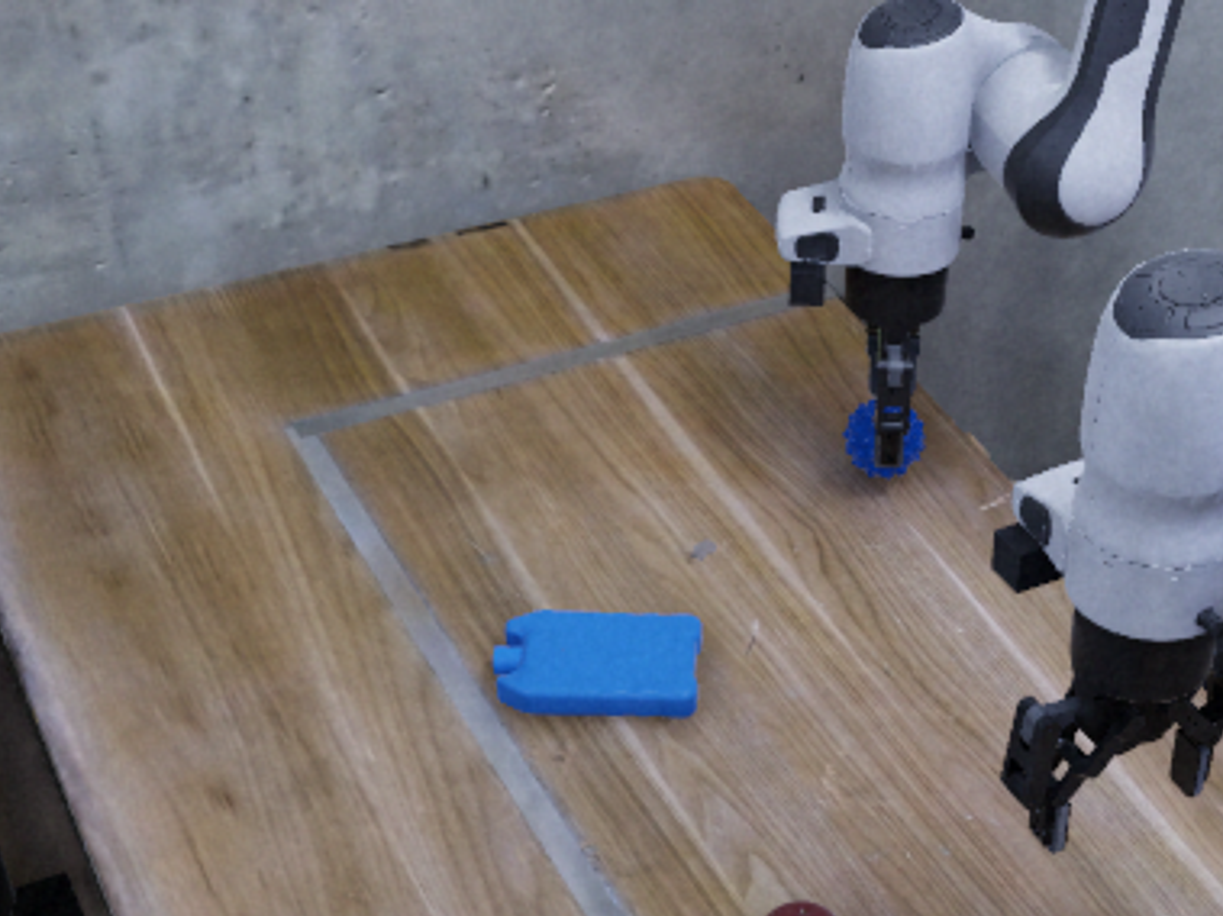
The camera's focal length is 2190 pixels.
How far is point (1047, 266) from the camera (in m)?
2.31
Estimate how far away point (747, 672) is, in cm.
153.0
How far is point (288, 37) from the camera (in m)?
1.76
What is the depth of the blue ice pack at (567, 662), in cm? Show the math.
Actual span ≈ 13.6 cm
Edge pixels: (494, 661), (693, 666)
Apparent span = sqrt((693 - 494)^2 + (666 - 661)^2) = 199 px
Depth = focal length * actual span / apparent span = 2190 * 13.6 / 199 = 149.7 cm
